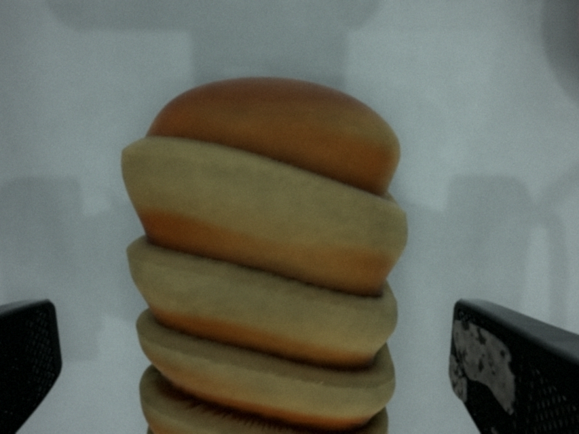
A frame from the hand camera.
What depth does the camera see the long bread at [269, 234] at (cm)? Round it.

8

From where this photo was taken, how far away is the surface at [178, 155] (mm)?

75

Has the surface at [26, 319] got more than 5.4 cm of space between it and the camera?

Yes.

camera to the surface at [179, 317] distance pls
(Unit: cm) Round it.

9

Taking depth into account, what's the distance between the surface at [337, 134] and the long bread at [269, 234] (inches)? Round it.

1

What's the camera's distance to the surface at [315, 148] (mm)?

77

